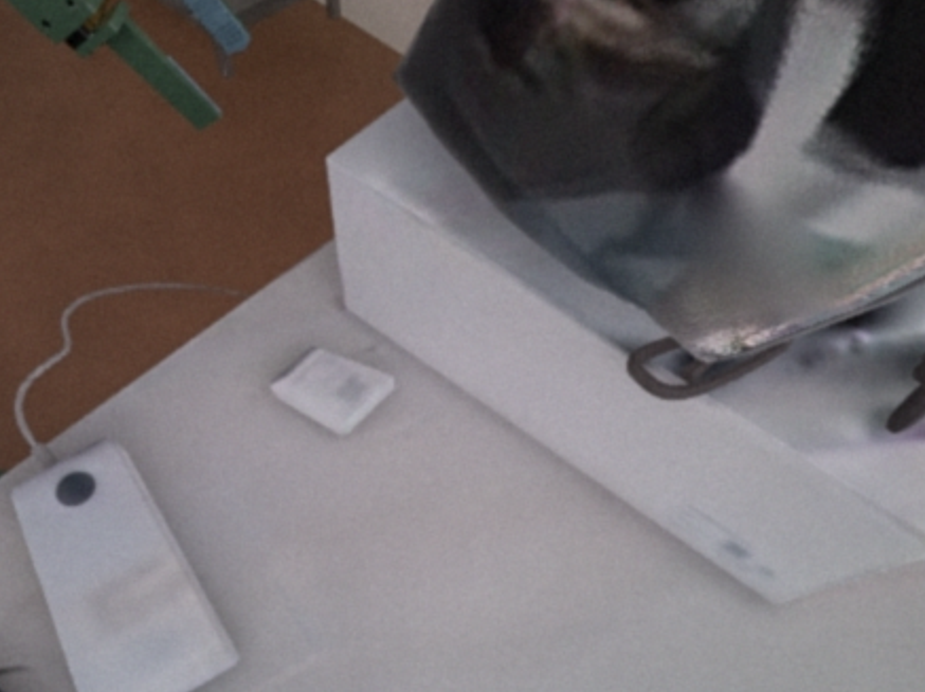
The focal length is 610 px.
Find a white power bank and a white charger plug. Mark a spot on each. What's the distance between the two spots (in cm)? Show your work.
White power bank: pixel (109, 606), depth ≈ 31.5 cm
White charger plug: pixel (329, 390), depth ≈ 38.5 cm
Difference in the image plane ≈ 15.4 cm
Depth difference = 38.5 − 31.5 = 7.0 cm
Straight-line distance = √(difference in the image plane² + depth difference²) = √(15.4² + 7.0²) = 16.9 cm
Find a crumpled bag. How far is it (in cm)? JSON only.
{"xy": [917, 134], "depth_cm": 15.4}
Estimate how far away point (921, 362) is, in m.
0.28
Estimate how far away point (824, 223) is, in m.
0.18
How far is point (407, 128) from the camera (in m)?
0.34
